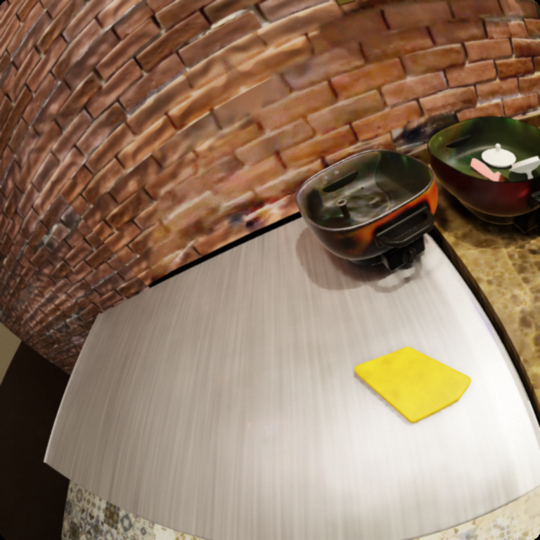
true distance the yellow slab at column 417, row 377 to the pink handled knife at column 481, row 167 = 19 in
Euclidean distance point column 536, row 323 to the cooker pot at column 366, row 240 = 14 in
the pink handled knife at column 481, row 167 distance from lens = 17 in
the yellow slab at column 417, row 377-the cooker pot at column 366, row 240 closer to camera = the yellow slab
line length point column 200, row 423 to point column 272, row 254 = 20 in
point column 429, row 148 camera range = 19 in
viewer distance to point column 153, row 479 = 16 in
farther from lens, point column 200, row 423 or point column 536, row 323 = point column 200, row 423
